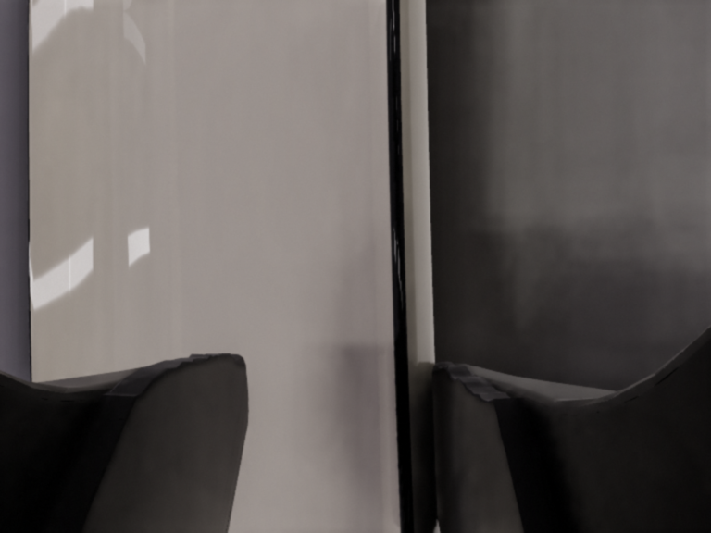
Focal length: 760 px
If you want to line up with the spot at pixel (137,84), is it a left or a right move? left
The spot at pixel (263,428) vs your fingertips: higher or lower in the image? Lower
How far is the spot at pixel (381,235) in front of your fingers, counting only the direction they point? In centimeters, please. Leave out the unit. 2.5
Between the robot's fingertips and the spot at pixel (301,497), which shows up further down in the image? The spot at pixel (301,497)
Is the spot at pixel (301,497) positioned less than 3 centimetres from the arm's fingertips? No
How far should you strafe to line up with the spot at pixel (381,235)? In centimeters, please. 0.8 right
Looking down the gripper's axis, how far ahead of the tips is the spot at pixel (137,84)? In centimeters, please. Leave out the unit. 11.6
